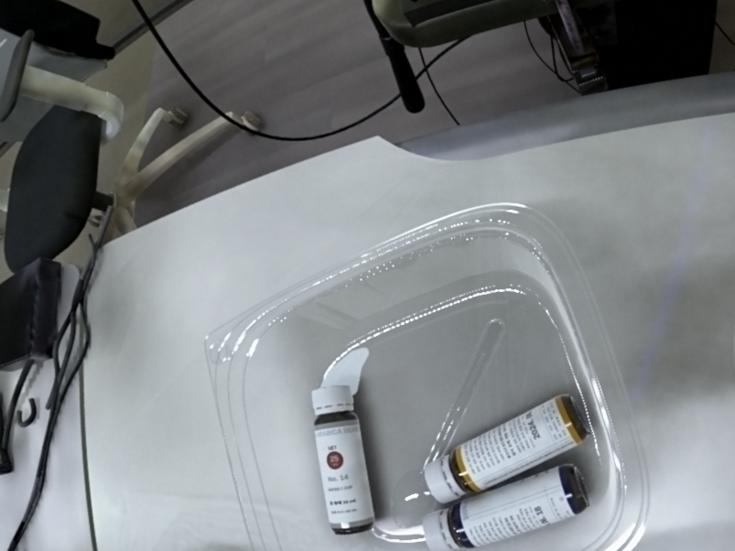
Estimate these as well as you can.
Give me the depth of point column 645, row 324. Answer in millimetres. 220 mm
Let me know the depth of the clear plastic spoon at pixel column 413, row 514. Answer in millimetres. 250 mm
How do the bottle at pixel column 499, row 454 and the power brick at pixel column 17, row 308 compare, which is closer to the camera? the bottle
